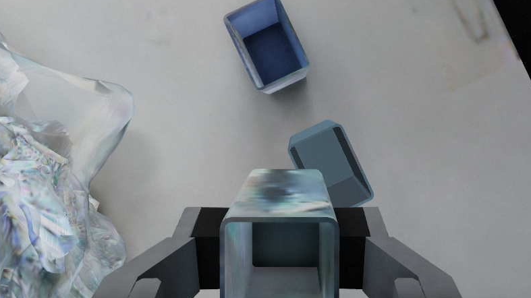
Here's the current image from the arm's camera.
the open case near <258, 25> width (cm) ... 3.0
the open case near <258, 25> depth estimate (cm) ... 26.0
